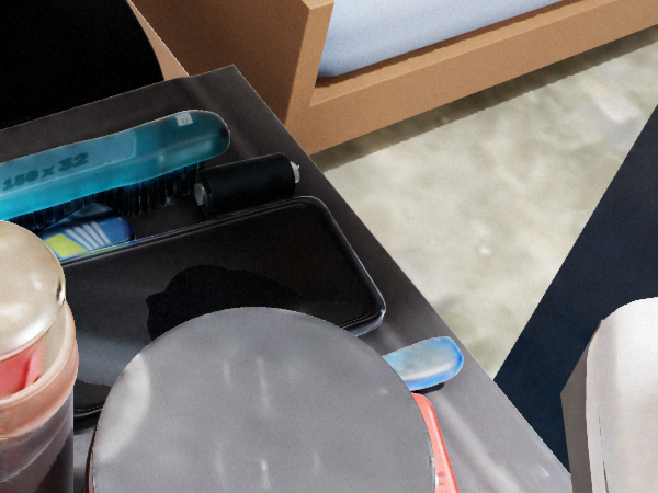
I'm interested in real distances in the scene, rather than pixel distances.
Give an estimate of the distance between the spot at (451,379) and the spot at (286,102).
It comes to 122.9 centimetres.
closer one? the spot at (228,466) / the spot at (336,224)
Pretty sure it's the spot at (228,466).
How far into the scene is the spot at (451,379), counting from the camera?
It's 51.9 centimetres away.
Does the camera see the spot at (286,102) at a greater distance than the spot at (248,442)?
Yes.
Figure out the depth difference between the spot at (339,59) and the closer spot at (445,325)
The spot at (339,59) is 116.3 centimetres farther back.
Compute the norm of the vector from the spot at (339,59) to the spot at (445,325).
Looks like 121.8 centimetres.
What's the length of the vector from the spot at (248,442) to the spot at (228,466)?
Looks like 1.1 centimetres.
